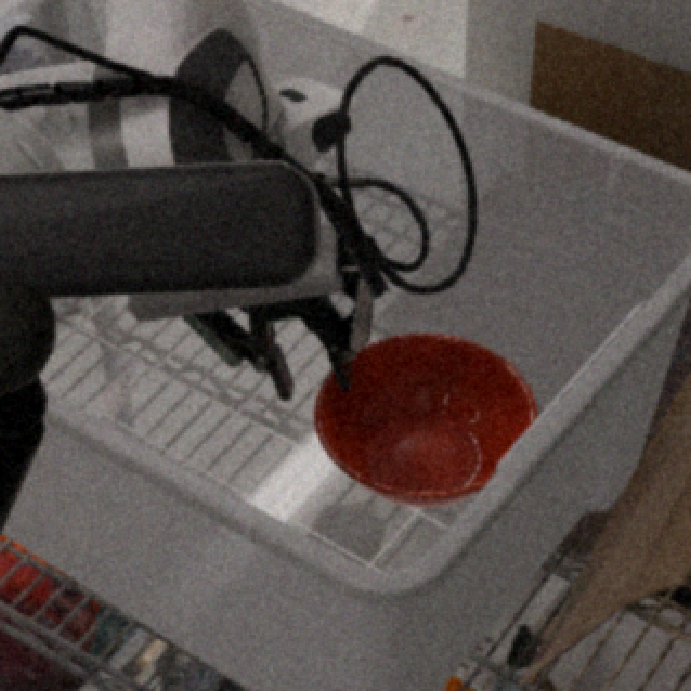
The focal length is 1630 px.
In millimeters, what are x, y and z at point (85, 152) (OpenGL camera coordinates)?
(-140, 103, -887)

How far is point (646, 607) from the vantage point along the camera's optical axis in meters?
1.139

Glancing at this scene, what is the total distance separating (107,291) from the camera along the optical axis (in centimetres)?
39.4

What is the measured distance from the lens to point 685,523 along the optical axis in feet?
3.029

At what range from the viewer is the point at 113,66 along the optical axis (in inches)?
33.44

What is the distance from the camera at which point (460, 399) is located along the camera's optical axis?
1.231m

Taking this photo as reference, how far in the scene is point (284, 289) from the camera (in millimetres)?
974

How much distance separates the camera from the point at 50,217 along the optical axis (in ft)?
1.283

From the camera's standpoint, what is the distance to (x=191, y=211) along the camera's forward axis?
39.0 cm

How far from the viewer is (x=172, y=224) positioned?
1.281 ft

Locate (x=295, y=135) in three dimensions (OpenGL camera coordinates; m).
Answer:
(-0.031, 0.129, -1.016)

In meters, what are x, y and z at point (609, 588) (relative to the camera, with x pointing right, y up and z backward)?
(0.155, -0.142, -0.946)
